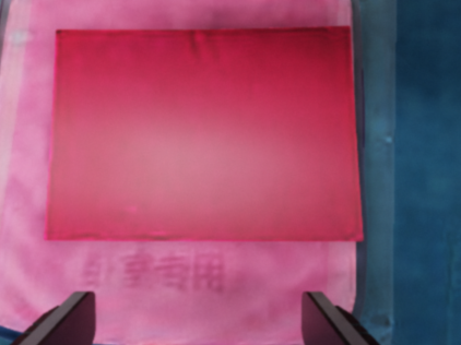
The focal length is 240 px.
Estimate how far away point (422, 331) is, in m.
0.174
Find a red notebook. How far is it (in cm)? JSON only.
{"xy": [129, 102], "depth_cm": 17.5}
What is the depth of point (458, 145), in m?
0.186
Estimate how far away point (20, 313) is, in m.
0.171
